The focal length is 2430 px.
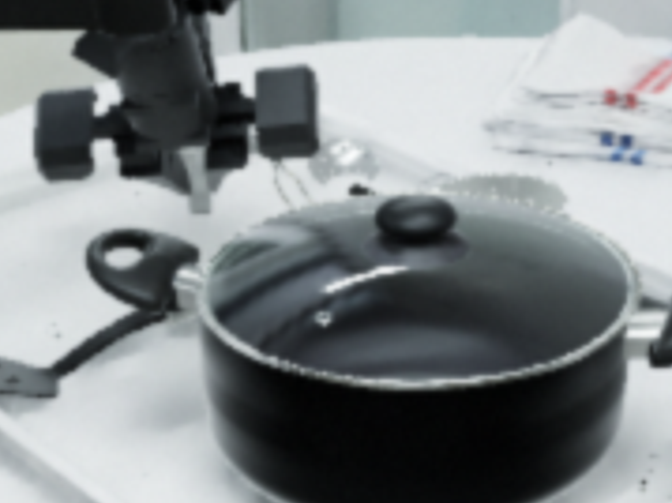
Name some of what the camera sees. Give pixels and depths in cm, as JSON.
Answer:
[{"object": "white striped towels", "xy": [538, 140], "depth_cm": 181.2}, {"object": "black pot", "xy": [268, 433], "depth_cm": 129.7}, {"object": "glass lid", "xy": [459, 324], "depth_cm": 128.2}, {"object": "folded towel", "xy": [640, 95], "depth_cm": 176.3}]

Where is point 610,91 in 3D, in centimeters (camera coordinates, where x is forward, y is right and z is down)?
(176.8, 19.9, -11.6)

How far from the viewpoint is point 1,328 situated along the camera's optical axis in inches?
61.28

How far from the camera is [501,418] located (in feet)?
4.16

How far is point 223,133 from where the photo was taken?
1577mm

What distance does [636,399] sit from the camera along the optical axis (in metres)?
1.45

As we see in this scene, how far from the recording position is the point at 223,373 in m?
1.32

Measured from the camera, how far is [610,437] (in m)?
1.34

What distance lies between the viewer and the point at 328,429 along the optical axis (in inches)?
50.15

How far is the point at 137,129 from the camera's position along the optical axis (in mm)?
1563
